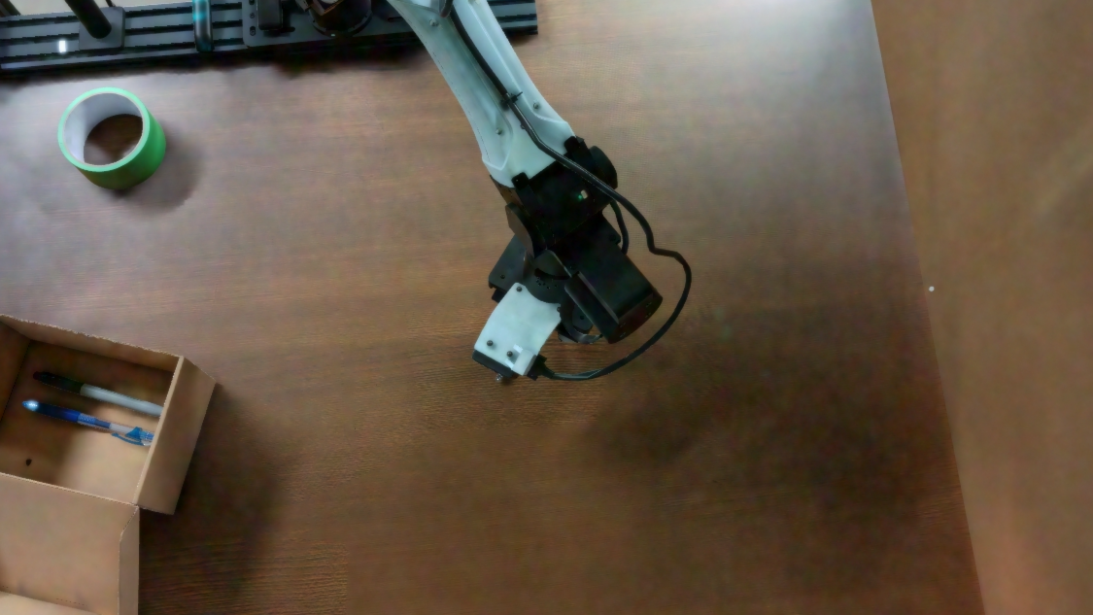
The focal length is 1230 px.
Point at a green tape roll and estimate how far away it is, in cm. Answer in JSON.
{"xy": [138, 167], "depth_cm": 121.0}
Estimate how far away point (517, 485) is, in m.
1.152
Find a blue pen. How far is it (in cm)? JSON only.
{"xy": [113, 427], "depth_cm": 115.1}
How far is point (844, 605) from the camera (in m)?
1.122
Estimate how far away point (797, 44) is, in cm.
128.9
